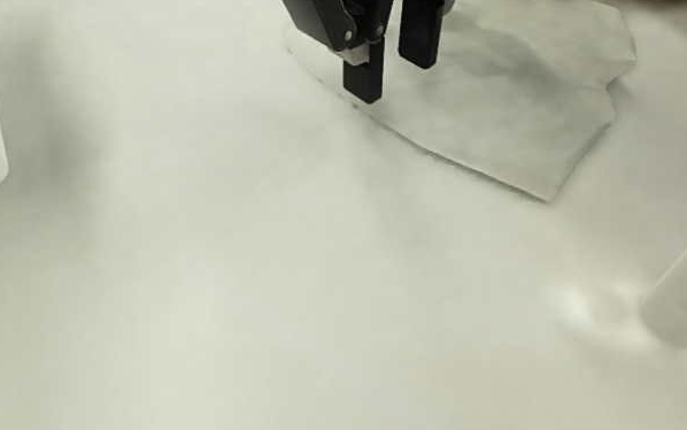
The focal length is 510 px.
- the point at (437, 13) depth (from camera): 24 cm
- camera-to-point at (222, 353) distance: 20 cm
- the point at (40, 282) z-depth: 22 cm
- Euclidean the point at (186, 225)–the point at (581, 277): 17 cm
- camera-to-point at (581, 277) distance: 23 cm
